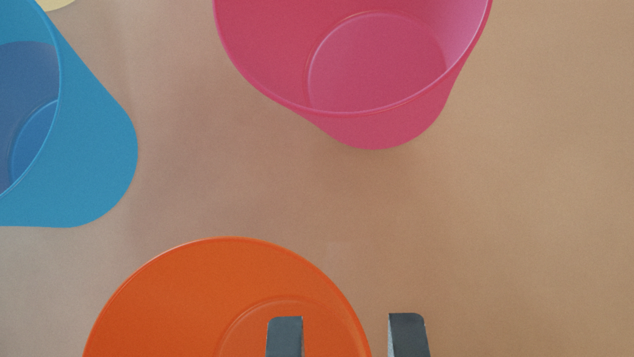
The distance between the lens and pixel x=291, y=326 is 16.7 centimeters.
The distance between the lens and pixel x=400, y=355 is 15.7 centimeters.
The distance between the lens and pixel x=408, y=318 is 16.8 centimeters.
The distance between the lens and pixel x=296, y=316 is 17.0 centimeters.
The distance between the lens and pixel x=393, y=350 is 16.0 centimeters.
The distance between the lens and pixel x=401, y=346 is 16.0 centimeters.
